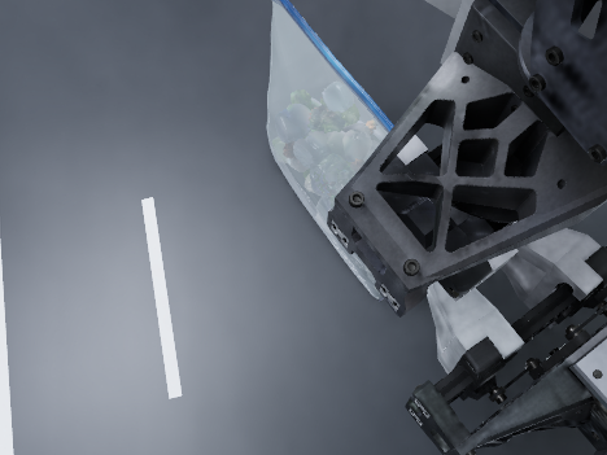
- Looking at this photo, what's the depth of the spot at pixel (125,143)?
- The camera is separated from the spot at pixel (125,143) by 0.499 meters.
- The spot at pixel (322,363) and the spot at pixel (358,184): which one is nearer to the camera?
- Of the spot at pixel (358,184) and the spot at pixel (322,363), the one nearer the lens is the spot at pixel (358,184).
- Can you tell me which is farther away, the spot at pixel (231,154) or the spot at pixel (554,371)?
- Of the spot at pixel (231,154) and the spot at pixel (554,371), the one sitting further away is the spot at pixel (231,154).
- What's the distance to the spot at pixel (60,393) from the camera position?
- Measured from the camera, the spot at pixel (60,393) is 0.436 meters away.
- Need depth of the spot at pixel (33,402) from the camera.
- The camera is separated from the spot at pixel (33,402) by 0.434 meters.
